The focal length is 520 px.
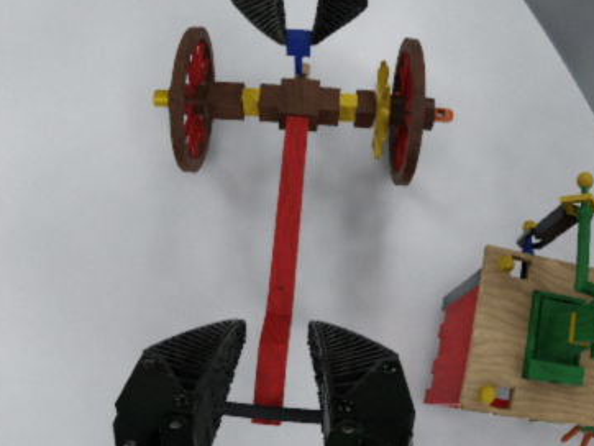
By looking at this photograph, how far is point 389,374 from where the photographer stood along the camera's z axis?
161 mm

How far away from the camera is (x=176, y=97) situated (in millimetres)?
291

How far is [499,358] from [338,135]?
218mm

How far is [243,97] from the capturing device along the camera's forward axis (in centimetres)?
32.8

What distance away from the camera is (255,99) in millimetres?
328

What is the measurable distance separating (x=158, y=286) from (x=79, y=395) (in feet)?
0.32

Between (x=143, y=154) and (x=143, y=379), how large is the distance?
25.7 cm

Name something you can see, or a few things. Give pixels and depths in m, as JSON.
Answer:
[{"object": "axle", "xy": [289, 102], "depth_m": 0.325}, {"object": "red bent bar", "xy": [284, 243], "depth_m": 0.296}, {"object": "wheel", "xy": [404, 133], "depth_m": 0.325}, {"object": "green drummer", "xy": [558, 328], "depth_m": 0.211}]

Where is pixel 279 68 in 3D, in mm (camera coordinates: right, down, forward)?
(-14, -126, 408)

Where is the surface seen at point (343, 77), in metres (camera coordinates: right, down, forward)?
(0.038, -0.117, 0.404)

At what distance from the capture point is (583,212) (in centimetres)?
19.4

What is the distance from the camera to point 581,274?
185mm

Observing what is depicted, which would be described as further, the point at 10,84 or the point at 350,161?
the point at 10,84

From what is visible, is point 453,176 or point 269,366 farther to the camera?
point 453,176

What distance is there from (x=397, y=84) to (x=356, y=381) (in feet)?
0.87

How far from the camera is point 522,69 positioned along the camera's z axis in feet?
1.34

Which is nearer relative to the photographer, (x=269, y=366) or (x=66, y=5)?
(x=269, y=366)

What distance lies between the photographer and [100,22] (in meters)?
0.43
